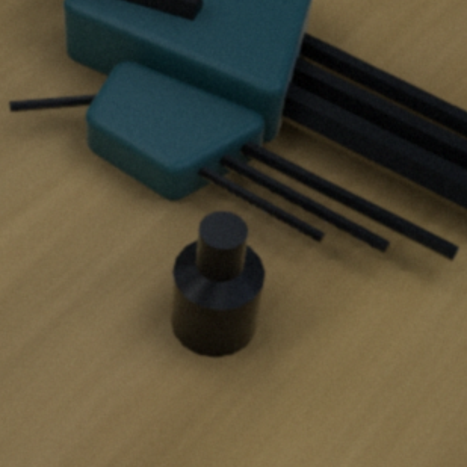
- closer to camera: the teal allen key holder or the black socket adapter?
- the black socket adapter
- Tell me how wide the black socket adapter is.
- approximately 1.9 cm
- How far would I have to move to get from the black socket adapter at (204, 299) to the teal allen key holder at (139, 12) in a straight line?
- approximately 9.1 cm
